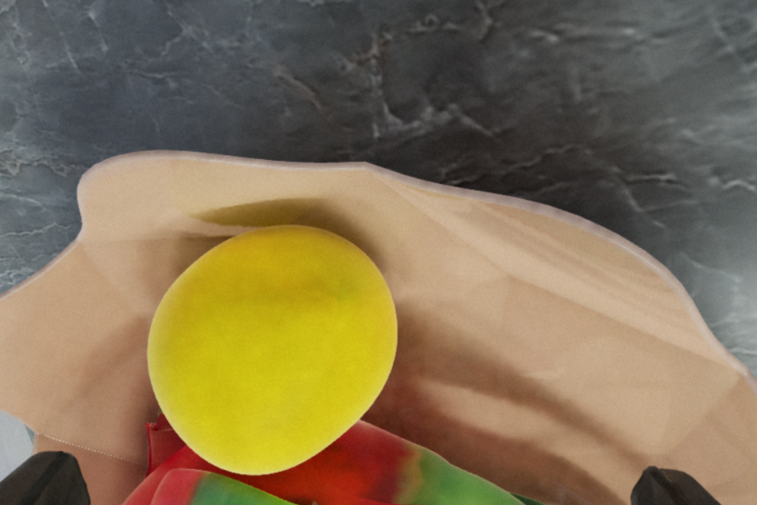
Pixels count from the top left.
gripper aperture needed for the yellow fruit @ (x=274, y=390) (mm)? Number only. 60
